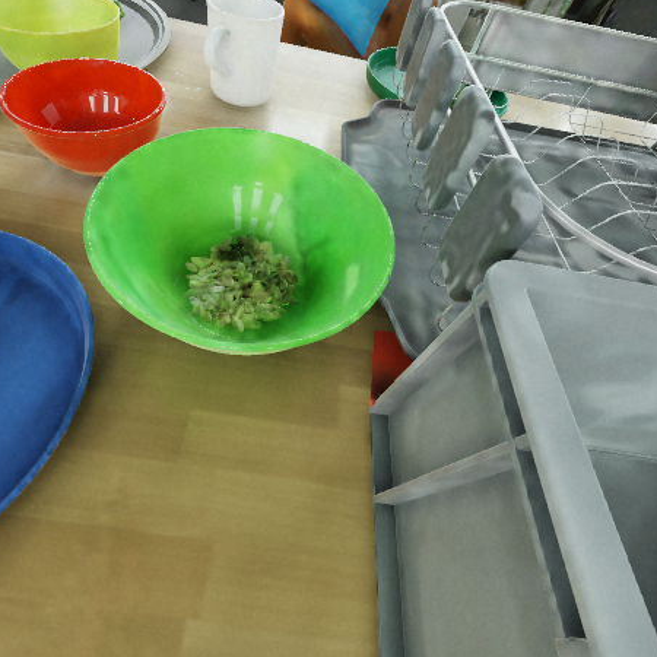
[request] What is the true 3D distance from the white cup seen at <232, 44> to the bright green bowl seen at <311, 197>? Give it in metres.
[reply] They're about 0.192 m apart.
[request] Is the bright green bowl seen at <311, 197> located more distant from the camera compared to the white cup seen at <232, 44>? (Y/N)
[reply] N
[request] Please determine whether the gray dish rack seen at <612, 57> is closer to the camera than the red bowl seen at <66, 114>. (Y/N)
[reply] N
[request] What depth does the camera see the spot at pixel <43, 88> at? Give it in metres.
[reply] Roughly 0.231 m from the viewpoint.
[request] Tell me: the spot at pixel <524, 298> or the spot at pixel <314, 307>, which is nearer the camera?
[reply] The spot at pixel <524, 298> is closer to the camera.
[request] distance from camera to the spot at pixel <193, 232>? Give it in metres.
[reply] I'd estimate 0.236 m.
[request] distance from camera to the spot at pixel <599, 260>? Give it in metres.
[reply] I'd estimate 0.300 m.
